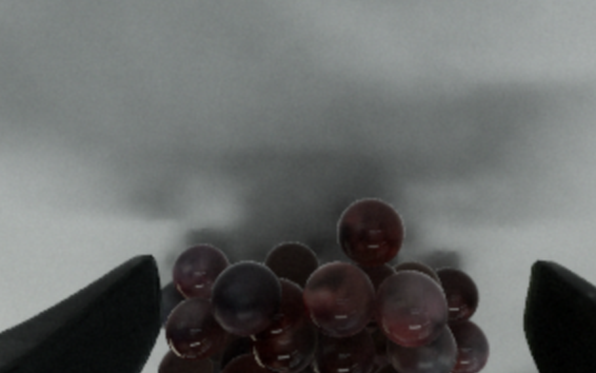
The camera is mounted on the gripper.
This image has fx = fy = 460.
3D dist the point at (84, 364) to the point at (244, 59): 7 centimeters
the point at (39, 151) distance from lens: 14 centimeters
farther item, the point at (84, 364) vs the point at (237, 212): the point at (237, 212)
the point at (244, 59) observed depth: 11 centimeters
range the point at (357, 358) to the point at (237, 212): 6 centimeters
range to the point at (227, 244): 17 centimeters
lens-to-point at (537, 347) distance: 11 centimeters
